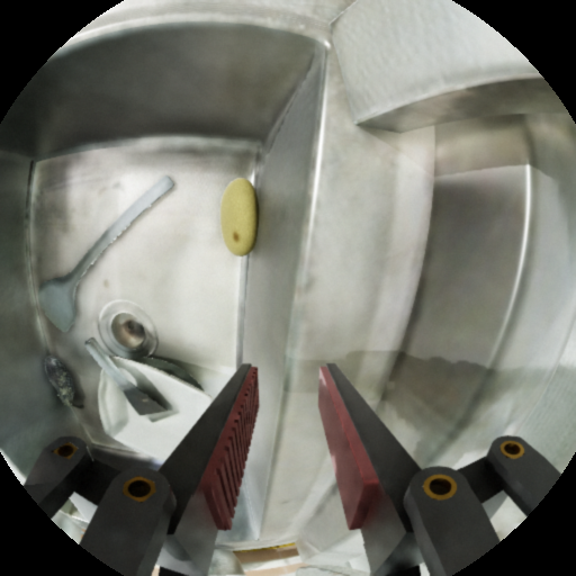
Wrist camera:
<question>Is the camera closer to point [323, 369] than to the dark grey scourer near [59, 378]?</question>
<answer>Yes.</answer>
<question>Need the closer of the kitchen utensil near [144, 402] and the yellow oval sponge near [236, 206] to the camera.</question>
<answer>the yellow oval sponge</answer>
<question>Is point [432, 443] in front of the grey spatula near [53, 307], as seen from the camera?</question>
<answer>Yes.</answer>
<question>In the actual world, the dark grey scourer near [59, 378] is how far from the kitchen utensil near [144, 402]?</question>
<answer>approx 19.5 centimeters</answer>
